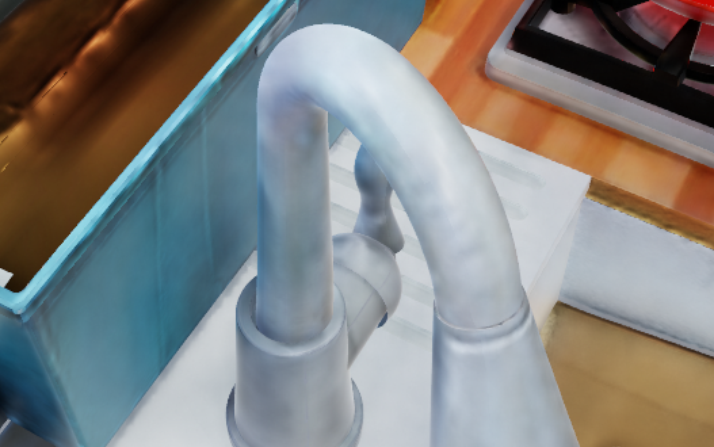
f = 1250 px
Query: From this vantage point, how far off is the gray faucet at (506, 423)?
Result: Roughly 11.1 inches.
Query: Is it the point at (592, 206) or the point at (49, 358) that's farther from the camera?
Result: The point at (592, 206).
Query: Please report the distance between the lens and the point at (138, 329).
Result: Roughly 14.9 inches.
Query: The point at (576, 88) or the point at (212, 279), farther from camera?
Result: The point at (576, 88).
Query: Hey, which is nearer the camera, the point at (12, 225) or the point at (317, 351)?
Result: The point at (12, 225).
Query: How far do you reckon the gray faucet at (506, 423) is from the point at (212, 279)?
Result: Roughly 6.3 inches.
